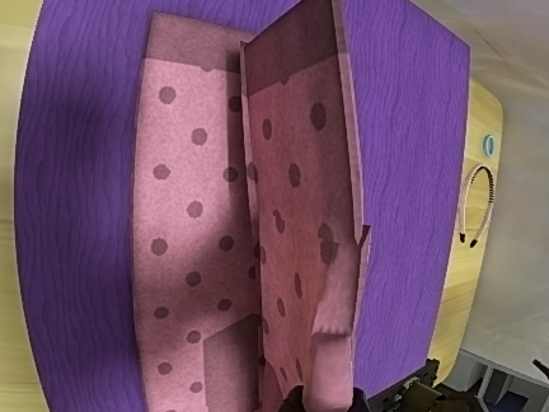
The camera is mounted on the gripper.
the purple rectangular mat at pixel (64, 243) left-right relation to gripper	Left.
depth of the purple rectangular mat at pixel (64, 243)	5 in.
